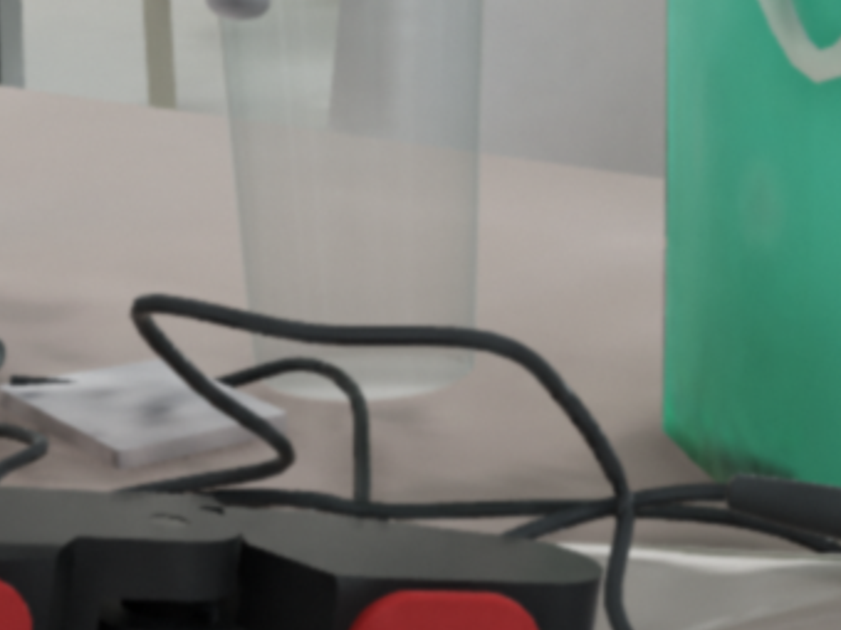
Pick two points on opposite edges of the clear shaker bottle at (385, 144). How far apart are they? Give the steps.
True size ≈ 7.5 cm
Edge pixels: (230, 144), (479, 144)
Apparent size = 479 - 230 = 249 px
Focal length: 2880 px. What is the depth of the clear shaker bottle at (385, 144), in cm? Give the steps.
Depth = focal length × true size / apparent size = 2880 × 7.5 / 249 = 86.7 cm
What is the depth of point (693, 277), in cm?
80.2
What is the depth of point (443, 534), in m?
0.43
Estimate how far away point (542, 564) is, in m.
0.42
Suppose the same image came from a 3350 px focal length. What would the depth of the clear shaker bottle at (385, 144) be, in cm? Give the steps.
Depth = focal length × true size / apparent size = 3350 × 7.5 / 249 = 100.9 cm
